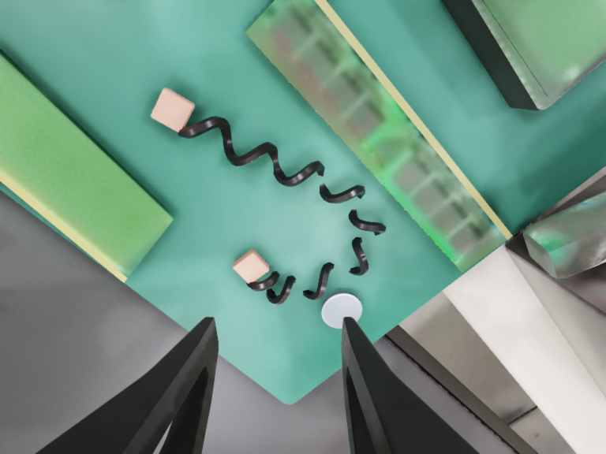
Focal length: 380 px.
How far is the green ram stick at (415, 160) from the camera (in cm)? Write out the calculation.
True span ≈ 14.0 cm
Edge pixels: (272, 2), (495, 248)
Apparent span = √((495 - 272)² + (248 - 2)²) = 332 px
Depth = focal length × true span / apparent span = 380 × 14.0 / 332 = 16.0 cm
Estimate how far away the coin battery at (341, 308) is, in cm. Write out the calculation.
True span ≈ 2.0 cm
Edge pixels: (321, 318), (359, 300)
Apparent span = √((359 - 321)² + (318 - 300)²) = 42 px
Depth = focal length × true span / apparent span = 380 × 2.0 / 42 = 18.1 cm
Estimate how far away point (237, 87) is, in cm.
14.3
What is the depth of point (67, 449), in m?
0.064
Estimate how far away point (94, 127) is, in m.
0.143
